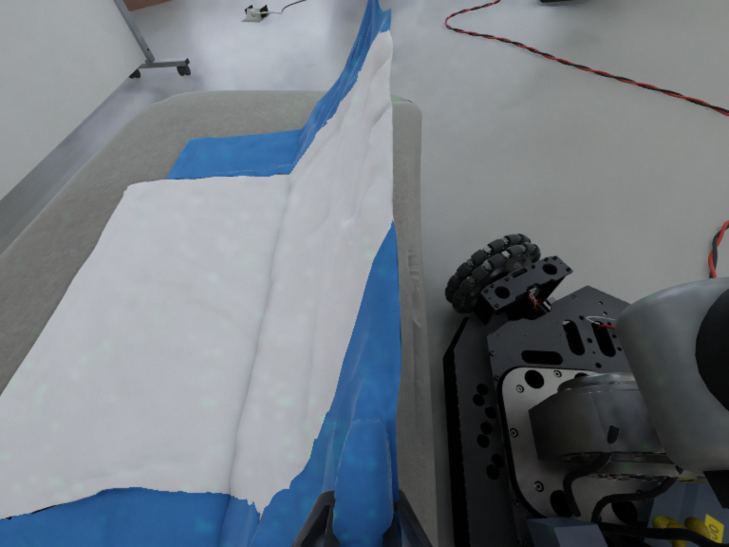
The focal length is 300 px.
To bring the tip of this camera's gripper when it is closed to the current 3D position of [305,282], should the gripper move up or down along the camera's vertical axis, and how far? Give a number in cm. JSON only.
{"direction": "up", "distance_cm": 4.1}

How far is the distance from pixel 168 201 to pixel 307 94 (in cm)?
33.3

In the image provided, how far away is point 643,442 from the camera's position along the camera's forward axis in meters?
0.277

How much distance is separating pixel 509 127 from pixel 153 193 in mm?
1079

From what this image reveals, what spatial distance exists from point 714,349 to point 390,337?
0.656 ft

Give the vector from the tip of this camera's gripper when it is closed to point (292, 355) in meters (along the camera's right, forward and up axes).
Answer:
(-0.044, 0.117, -0.002)

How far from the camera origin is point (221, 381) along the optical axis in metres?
0.237

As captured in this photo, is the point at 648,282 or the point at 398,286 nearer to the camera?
the point at 398,286

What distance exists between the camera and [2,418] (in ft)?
0.753

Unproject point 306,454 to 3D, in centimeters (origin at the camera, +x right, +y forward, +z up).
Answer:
(-2.6, 13.5, -8.0)

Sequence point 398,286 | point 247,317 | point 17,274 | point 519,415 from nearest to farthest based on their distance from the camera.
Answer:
point 398,286, point 247,317, point 17,274, point 519,415

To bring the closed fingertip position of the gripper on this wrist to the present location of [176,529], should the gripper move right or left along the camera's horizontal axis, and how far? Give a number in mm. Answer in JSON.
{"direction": "left", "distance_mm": 115}

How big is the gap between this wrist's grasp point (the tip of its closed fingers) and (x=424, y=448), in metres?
0.212

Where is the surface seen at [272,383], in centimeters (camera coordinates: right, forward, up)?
(-5.8, 19.4, -7.0)

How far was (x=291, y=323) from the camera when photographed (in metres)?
0.206

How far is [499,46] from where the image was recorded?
140.9cm

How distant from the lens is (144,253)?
31.8 cm

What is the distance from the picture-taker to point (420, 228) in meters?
0.396

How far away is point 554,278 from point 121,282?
598mm

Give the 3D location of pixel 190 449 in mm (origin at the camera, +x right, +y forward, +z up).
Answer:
(-120, 210, -122)

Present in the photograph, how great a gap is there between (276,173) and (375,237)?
313 mm

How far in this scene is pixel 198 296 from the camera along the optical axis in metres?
0.281

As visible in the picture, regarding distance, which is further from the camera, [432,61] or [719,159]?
[432,61]

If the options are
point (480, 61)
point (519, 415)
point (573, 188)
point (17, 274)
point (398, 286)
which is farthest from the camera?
point (480, 61)

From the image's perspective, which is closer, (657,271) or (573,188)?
(657,271)

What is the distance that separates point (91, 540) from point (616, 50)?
2021 mm

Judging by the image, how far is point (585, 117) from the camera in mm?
1046
